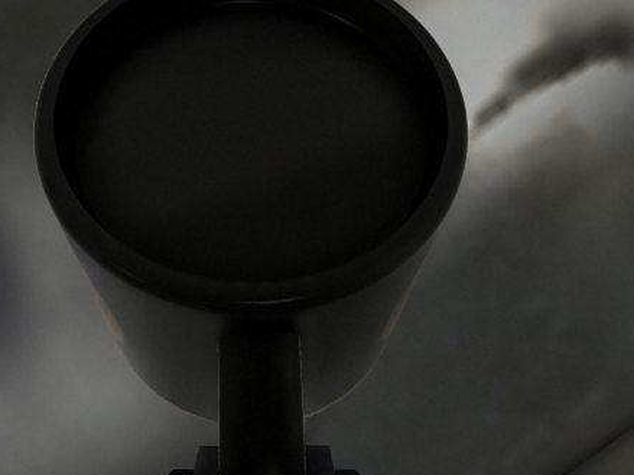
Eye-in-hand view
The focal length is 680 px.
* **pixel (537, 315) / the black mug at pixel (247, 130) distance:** 14.9 cm
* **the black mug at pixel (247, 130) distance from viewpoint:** 14.3 cm
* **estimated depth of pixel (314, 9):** 16.0 cm
